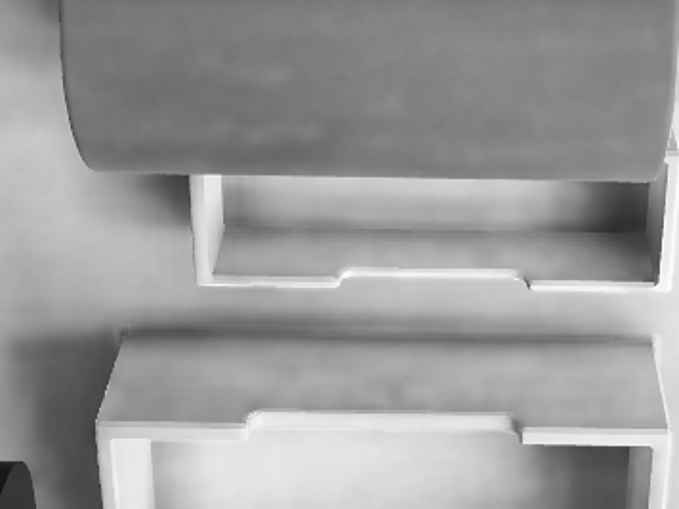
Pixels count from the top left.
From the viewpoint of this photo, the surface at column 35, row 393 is two hundred sixteen millimetres away.
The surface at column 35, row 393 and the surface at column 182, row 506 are twenty-five millimetres apart.
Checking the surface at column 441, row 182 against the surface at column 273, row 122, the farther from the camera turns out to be the surface at column 441, row 182.
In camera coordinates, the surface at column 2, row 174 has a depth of two hundred one millimetres.
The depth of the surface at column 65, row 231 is two hundred four millimetres.
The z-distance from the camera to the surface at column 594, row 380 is one hundred ninety-nine millimetres.
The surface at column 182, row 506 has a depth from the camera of two hundred twenty-three millimetres.
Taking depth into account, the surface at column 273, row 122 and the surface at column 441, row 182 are forty-two millimetres apart.
